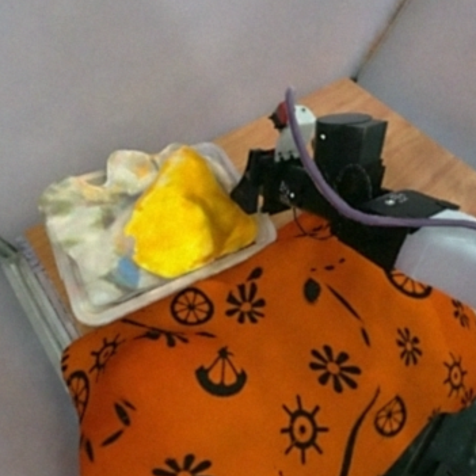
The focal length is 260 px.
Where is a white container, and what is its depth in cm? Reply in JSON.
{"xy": [65, 266], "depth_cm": 39.2}
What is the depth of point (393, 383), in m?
0.311
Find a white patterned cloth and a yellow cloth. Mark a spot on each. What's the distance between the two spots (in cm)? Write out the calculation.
White patterned cloth: pixel (73, 229), depth ≈ 37.4 cm
Yellow cloth: pixel (183, 238), depth ≈ 40.6 cm
Gap in the image plane ≈ 15.2 cm
Depth gap = 40.6 − 37.4 = 3.2 cm
Total distance = √(gap in the image plane² + depth gap²) = √(15.2² + 3.2²) = 15.5 cm
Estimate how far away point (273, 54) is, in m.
0.623
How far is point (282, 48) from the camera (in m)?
0.626
